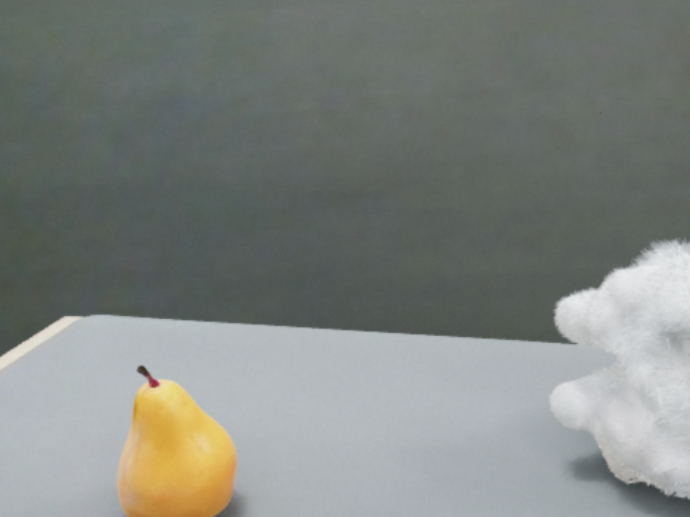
the yellow-orange pear near <180, 460> distance from viewpoint (millimeters): 596
depth to the surface at <165, 464> (millimeters): 595
distance the surface at <165, 464> to the surface at <676, 61> (millimeters): 582
viewer distance to the white plush toy near <687, 396> (millimeters): 564
the surface at <408, 295>/the surface at <676, 61> farther from lens: surface at <408, 295>
lens-to-surface at <354, 151> distance (millimeters): 1008
